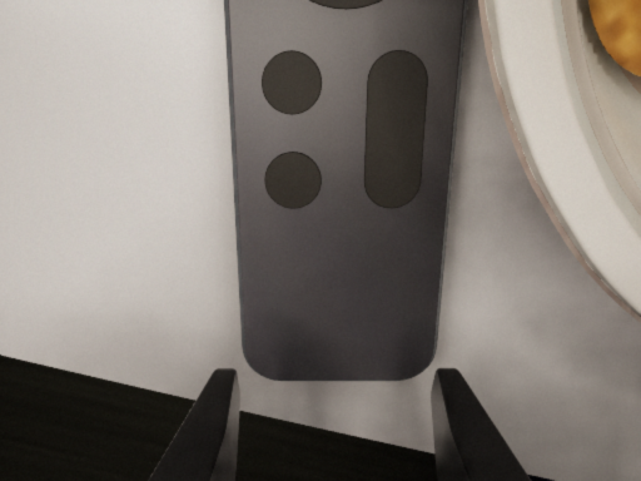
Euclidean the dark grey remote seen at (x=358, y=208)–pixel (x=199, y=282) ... 0.04 m
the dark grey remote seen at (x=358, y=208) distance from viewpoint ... 0.13 m
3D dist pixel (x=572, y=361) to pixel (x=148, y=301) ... 0.11 m
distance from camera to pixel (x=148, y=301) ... 0.15 m
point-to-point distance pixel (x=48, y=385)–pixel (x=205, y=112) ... 1.09 m
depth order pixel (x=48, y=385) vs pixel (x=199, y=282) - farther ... pixel (x=48, y=385)
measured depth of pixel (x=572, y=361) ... 0.16 m
